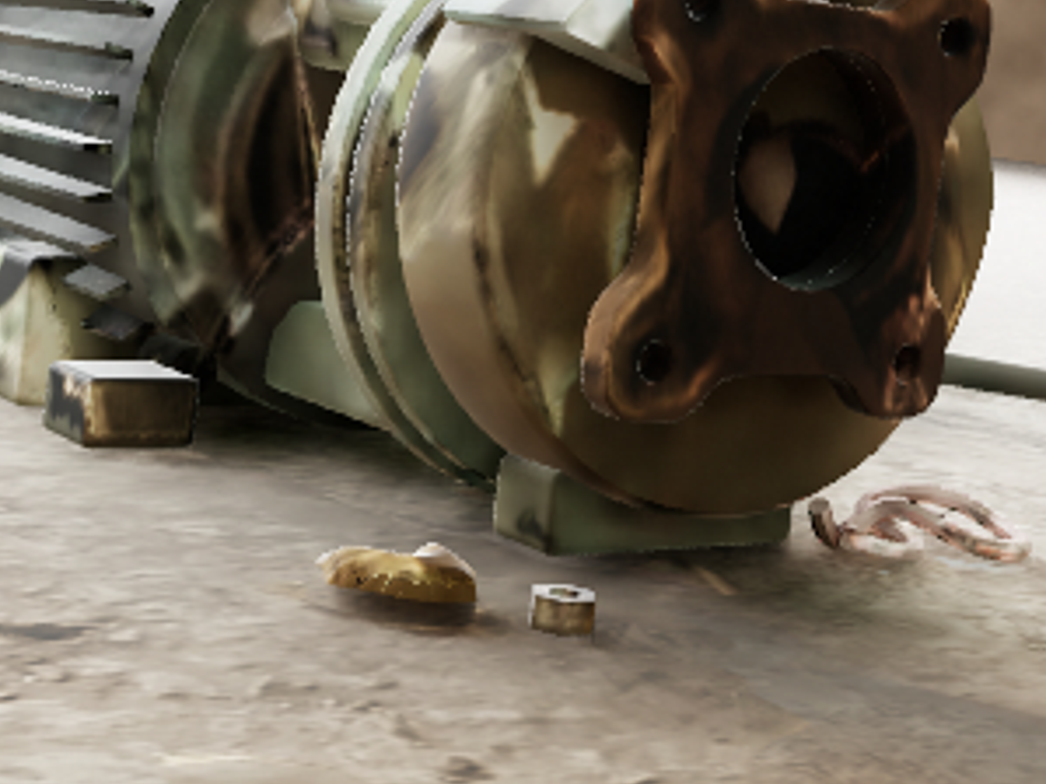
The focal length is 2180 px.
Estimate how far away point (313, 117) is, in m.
0.923
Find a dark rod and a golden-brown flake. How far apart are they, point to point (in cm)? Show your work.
Dark rod: pixel (1016, 386), depth ≈ 138.3 cm
Golden-brown flake: pixel (400, 572), depth ≈ 66.4 cm
Difference in the image plane ≈ 26.2 cm
Depth difference = 138.3 - 66.4 = 71.9 cm
Total distance = sqrt(difference in the image plane^2 + depth difference^2) = sqrt(26.2^2 + 71.9^2) = 76.5 cm
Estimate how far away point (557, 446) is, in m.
0.756
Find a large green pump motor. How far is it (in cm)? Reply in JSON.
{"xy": [718, 246], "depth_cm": 73.8}
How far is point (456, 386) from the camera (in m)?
0.775
